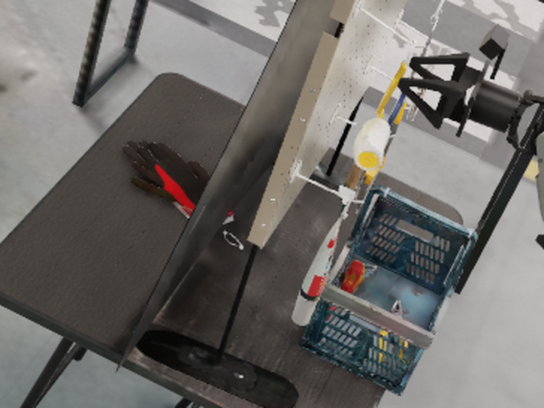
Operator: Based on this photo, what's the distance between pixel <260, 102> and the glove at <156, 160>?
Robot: About 0.65 metres
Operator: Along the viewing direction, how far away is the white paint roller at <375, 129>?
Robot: About 1.88 metres
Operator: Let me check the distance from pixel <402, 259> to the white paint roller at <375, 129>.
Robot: About 0.61 metres
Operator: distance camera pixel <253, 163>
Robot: About 2.37 metres
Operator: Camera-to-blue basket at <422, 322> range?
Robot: About 2.40 metres
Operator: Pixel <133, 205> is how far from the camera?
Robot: About 2.42 metres
